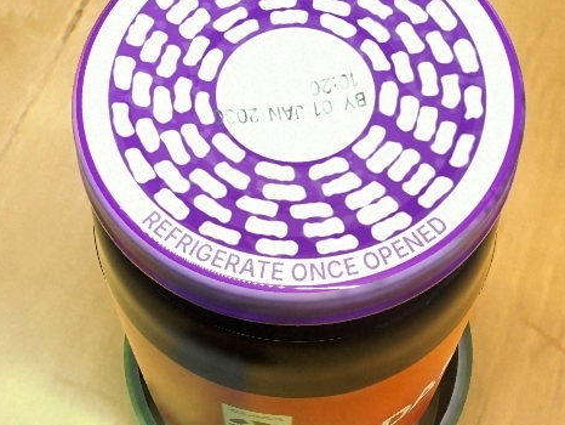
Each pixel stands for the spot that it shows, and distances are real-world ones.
1. Report the point-to-point distance between the spot at pixel (334,389) and the spot at pixel (399,266).
About 0.036 m.
2. Say which is more distant from the camera: the spot at pixel (468,202) or the spot at pixel (92,323).
The spot at pixel (92,323).
3. Depth reading at the spot at pixel (334,389)?
About 0.165 m.
4. Depth to the spot at pixel (399,266), please.
About 0.136 m.
5. Give me the difference in range between the spot at pixel (3,292) and the spot at pixel (391,363), the first being farther.
About 0.112 m.
6. how far between the spot at pixel (3,292) and the spot at pixel (92,323)
About 0.027 m.
7. Give me the depth of the spot at pixel (192,66).
About 0.152 m.
